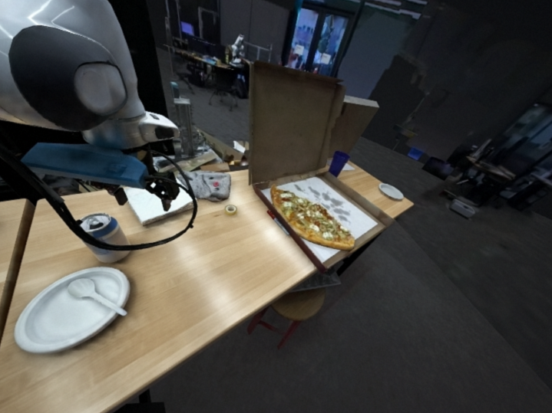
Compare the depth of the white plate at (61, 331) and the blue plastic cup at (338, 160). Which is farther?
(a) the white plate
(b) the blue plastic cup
(b)
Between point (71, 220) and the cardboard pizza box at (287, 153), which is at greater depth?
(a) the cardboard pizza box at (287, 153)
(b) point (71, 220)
(a)
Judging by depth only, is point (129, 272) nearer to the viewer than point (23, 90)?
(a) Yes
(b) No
(b)
